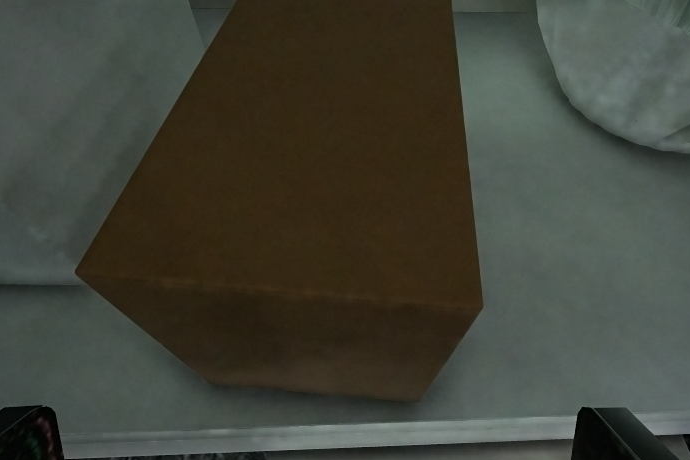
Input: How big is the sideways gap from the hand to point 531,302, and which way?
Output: Right 8 centimetres
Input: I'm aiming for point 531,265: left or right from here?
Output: Right
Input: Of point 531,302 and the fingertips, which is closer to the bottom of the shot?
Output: The fingertips
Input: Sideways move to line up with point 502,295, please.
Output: Right 7 centimetres
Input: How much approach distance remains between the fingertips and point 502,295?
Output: 8 centimetres
